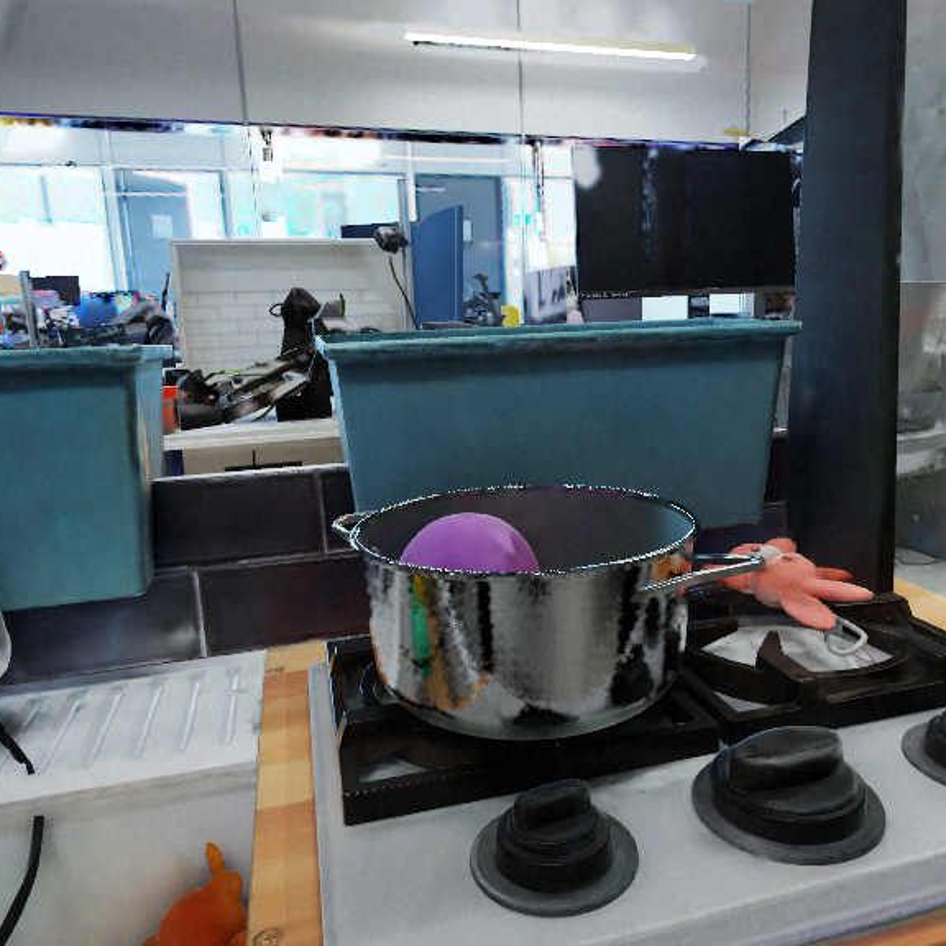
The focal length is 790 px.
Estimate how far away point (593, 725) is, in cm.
25.9
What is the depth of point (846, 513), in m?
0.468
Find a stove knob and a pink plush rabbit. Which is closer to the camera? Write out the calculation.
Stove knob: pixel (551, 854), depth: about 22.4 cm
Pink plush rabbit: pixel (797, 587), depth: about 35.5 cm
Depths: 22.4 < 35.5
Closer to the camera: stove knob
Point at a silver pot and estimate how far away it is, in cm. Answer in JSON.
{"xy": [610, 657], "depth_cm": 25.3}
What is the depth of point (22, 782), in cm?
31.7
